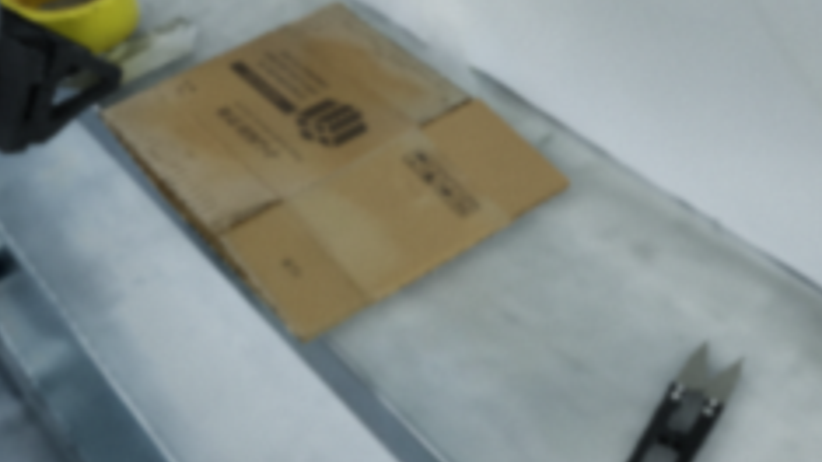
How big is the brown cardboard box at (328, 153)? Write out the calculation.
Real size: about 18.5 cm
Endpoints: (195, 233), (450, 80)
Apparent size = sqrt((450 - 195)^2 + (233 - 80)^2) = 297 px
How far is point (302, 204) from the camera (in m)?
0.652
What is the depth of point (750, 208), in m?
0.596
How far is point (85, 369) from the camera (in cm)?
164.8
